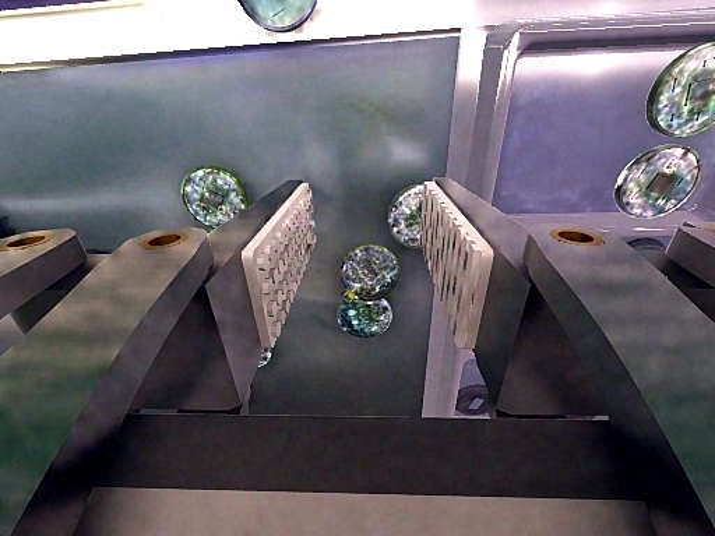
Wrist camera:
> How far does the spot at column 157, row 175 lie from the point of view of this shot? Tell me briefly.
About 0.132 m.
> depth of the spot at column 441, row 277
Answer in a sentence.
The spot at column 441, row 277 sits about 0.073 m away.
> Given 0.3 m, is the spot at column 224, row 164 nearer the camera than that? Return a boolean.
true
> From this vantage point, how far off is the spot at column 106, row 113? Tell me briefly.
0.122 m, roughly.
> distance camera the spot at column 690, row 194
Answer in a sentence.
I'd say 0.120 m.
> For this image, determine the depth of the spot at column 633, row 210. Tell me briefly.
0.124 m from the camera.
> In this picture, how far from the camera is the spot at column 407, row 323? Tell me briefly.
Around 0.165 m.
> Kindly provide the distance between the spot at column 224, row 164 and the spot at column 441, row 277. Tell me briefly.
Best guess: 0.106 m.
